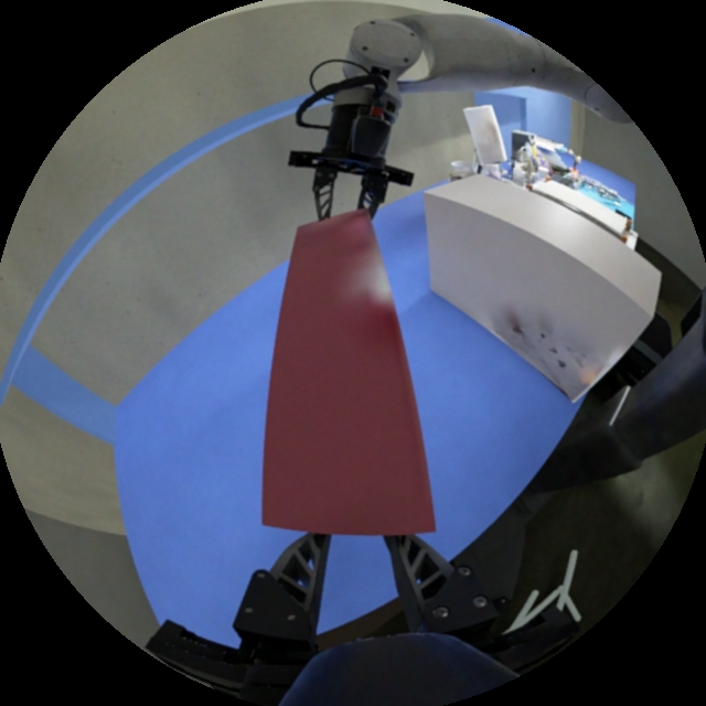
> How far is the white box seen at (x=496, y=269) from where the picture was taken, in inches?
about 9.9 in
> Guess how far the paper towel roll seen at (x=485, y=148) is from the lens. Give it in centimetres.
about 38.5 cm
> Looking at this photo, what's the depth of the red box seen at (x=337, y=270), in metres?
about 0.202 m
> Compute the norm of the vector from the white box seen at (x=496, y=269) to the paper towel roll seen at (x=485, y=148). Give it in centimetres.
about 42.1 cm
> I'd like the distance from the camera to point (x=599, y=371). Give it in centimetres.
about 18.0 cm
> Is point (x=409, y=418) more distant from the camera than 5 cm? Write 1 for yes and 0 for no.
1
